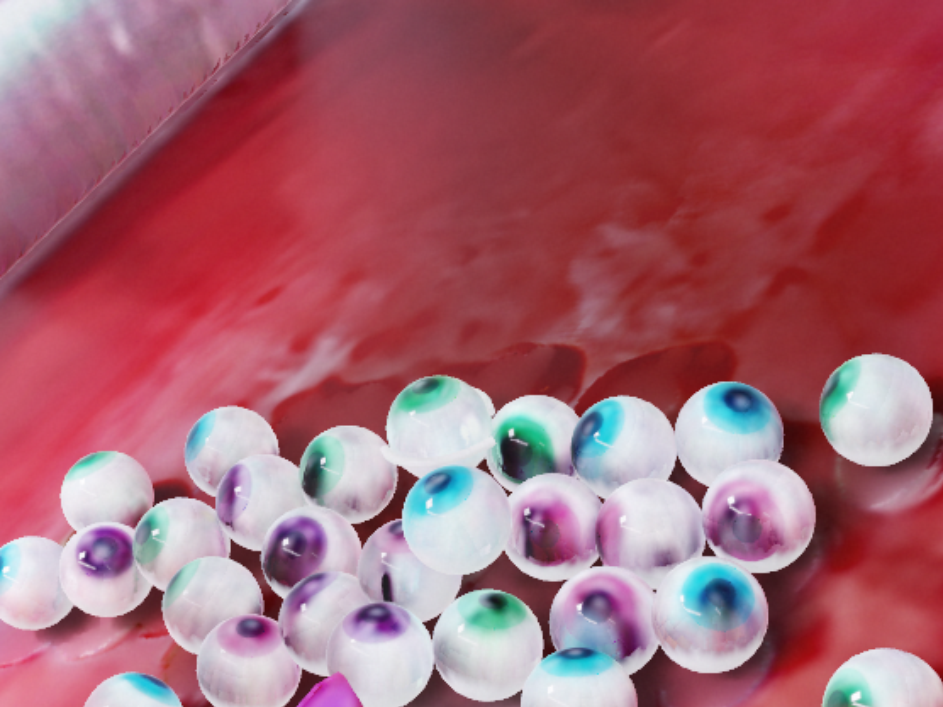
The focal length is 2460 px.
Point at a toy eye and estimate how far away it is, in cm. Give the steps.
Location: (111, 587)
Endpoints: (88, 525), (116, 615)
Apparent size = sqrt((116 - 88)^2 + (615 - 525)^2) = 94 px
Actual size ≈ 1.8 cm
Depth = focal length * actual size / apparent size = 2460 * 1.8 / 94 = 47.1 cm
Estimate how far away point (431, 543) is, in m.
0.407
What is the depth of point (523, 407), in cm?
43.6
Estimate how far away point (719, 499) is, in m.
0.395
